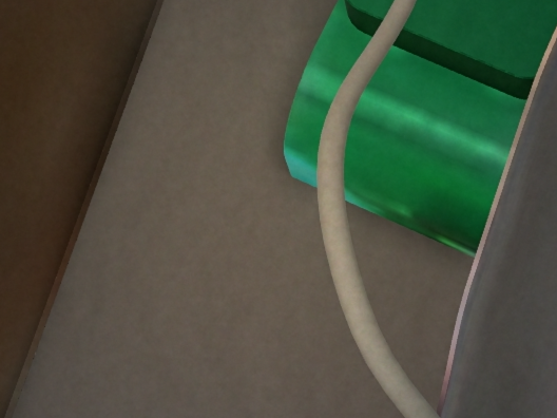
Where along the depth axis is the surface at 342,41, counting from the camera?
55.4 centimetres
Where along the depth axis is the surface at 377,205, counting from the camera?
57.2 centimetres
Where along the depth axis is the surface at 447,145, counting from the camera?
54.5 centimetres
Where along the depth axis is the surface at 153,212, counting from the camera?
58.9 centimetres
